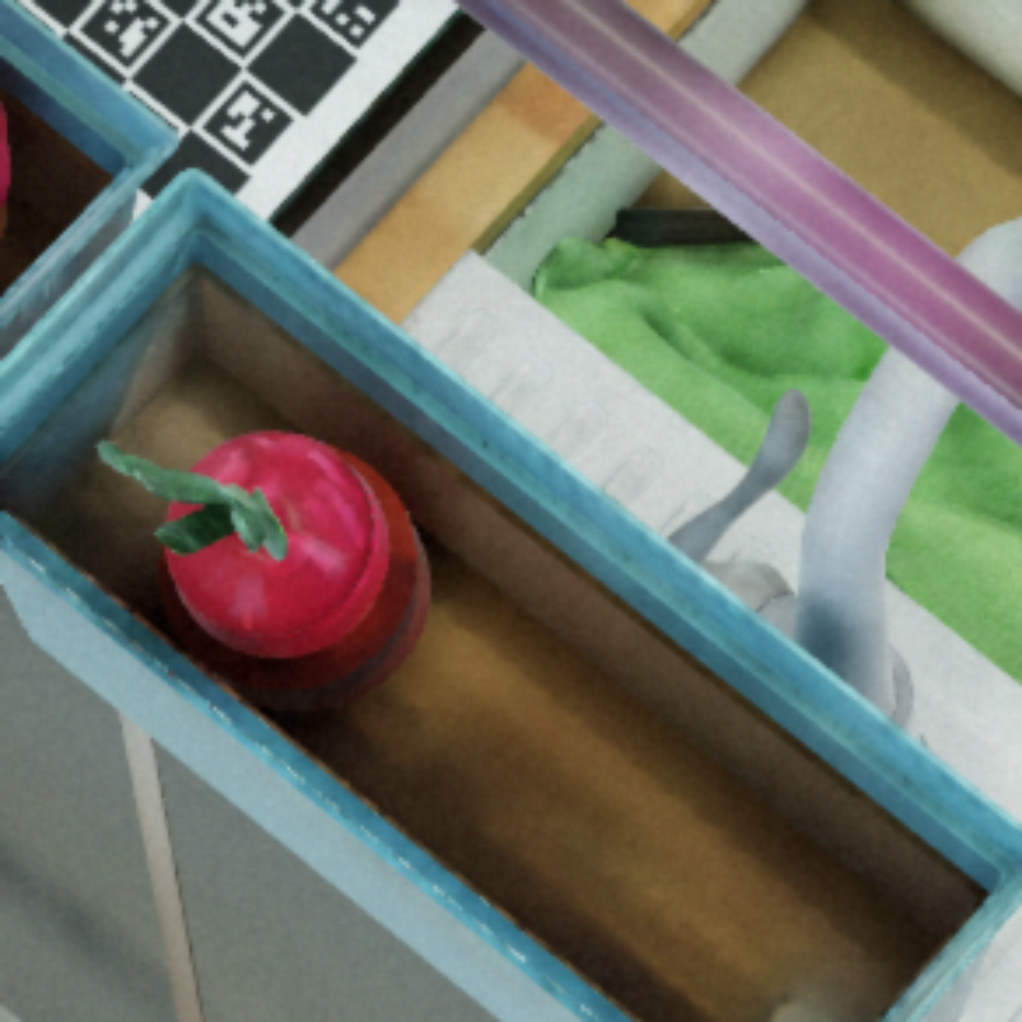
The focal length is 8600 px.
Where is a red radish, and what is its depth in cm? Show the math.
Location: (288, 579)
Opposite edges: (220, 444), (333, 643)
Apparent size = √((333 - 220)² + (643 - 444)²) = 229 px
Physical size ≈ 5.2 cm
Depth = focal length × physical size / apparent size = 8600 × 5.2 / 229 = 195.3 cm
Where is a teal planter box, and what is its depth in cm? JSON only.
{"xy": [544, 715], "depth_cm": 199.9}
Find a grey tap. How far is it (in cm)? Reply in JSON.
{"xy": [754, 582], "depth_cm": 205.9}
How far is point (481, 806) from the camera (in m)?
1.991
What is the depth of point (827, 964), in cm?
198.2
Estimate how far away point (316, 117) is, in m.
2.113
